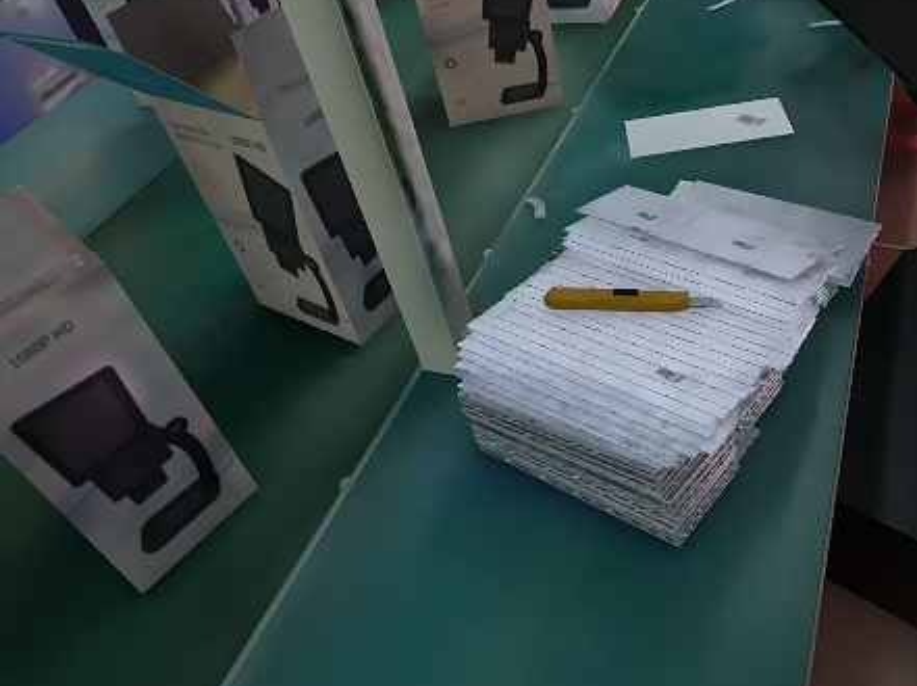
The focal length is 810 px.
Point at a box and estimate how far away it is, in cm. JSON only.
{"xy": [473, 34], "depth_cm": 94.8}
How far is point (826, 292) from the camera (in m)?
0.674
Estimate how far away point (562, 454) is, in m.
0.543
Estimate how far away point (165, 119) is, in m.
0.678
